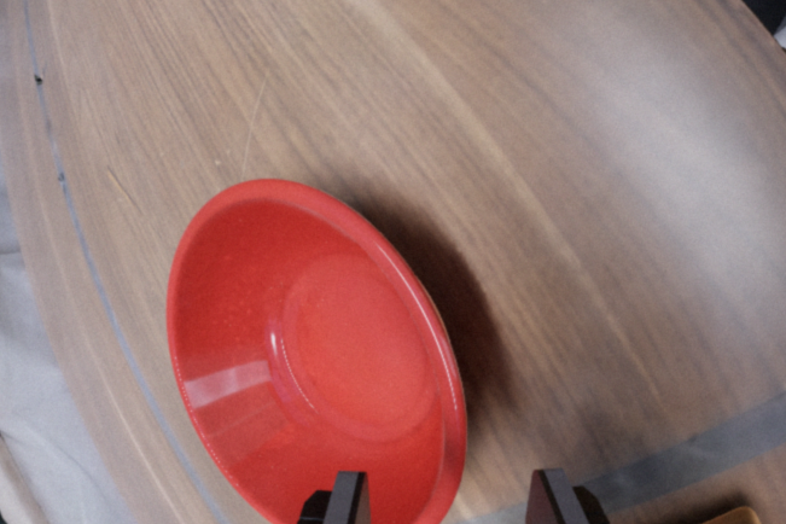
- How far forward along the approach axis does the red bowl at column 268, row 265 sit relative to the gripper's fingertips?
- 12.8 cm
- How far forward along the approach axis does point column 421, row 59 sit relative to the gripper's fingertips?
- 10.5 cm
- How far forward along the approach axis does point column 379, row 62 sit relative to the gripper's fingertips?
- 11.5 cm
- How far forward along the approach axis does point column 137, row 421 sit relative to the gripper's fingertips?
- 25.7 cm
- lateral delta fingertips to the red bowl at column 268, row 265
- 8.2 cm to the left
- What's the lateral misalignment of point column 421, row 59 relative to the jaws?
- 0.7 cm to the left
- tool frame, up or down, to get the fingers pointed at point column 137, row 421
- down
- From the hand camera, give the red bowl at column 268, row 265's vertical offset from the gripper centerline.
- 3.7 cm up
